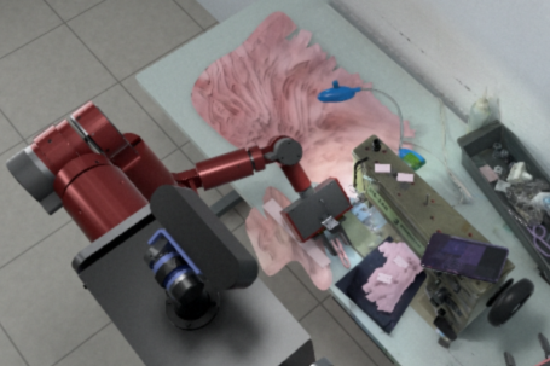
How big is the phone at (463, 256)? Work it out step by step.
True size ≈ 15.8 cm
Edge pixels: (425, 248), (503, 266)
Apparent size = sqrt((503 - 425)^2 + (266 - 248)^2) = 80 px
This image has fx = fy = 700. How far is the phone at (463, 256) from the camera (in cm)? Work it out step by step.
Distance from the camera = focal length * true size / apparent size = 700 * 15.8 / 80 = 138.2 cm
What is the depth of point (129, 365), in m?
2.298
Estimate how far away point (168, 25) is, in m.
3.011
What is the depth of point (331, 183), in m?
1.639
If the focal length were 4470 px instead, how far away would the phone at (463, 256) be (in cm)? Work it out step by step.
Distance from the camera = focal length * true size / apparent size = 4470 * 15.8 / 80 = 882.8 cm
